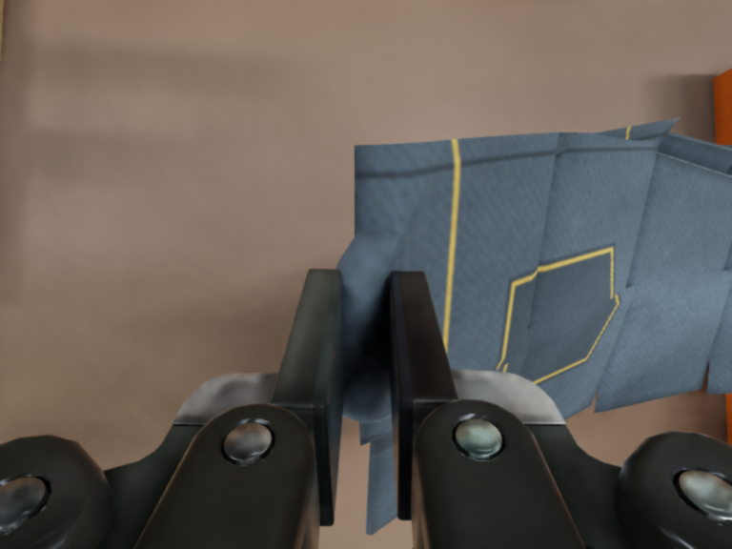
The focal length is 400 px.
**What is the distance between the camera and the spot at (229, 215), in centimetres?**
~32.2 centimetres

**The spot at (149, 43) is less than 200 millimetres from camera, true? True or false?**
false

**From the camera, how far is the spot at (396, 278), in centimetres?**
~7.6 centimetres

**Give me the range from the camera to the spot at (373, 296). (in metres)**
~0.076 metres

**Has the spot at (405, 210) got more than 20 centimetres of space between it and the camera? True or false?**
false

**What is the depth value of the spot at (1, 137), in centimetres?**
~32.1 centimetres

